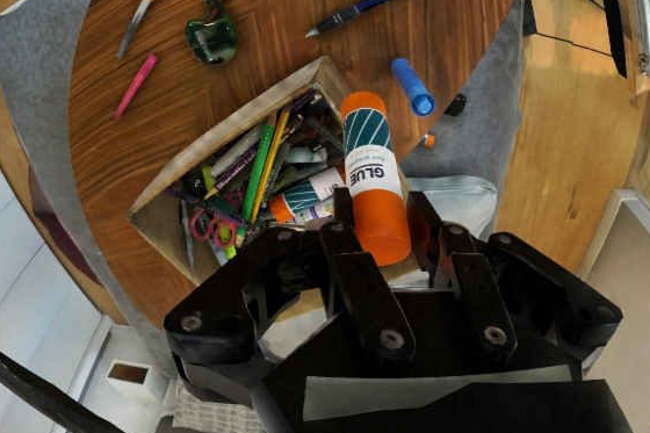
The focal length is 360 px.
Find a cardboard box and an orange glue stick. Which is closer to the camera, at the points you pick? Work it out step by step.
Cardboard box: at (158, 210), depth ≈ 35.8 cm
Orange glue stick: at (361, 149), depth ≈ 17.6 cm
Depths: 17.6 < 35.8
Answer: orange glue stick
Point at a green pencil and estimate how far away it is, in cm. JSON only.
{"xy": [266, 131], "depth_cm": 29.8}
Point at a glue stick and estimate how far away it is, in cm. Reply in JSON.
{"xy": [311, 192], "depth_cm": 35.4}
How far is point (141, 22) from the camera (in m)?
0.30
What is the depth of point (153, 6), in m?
0.29
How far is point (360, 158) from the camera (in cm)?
17.3
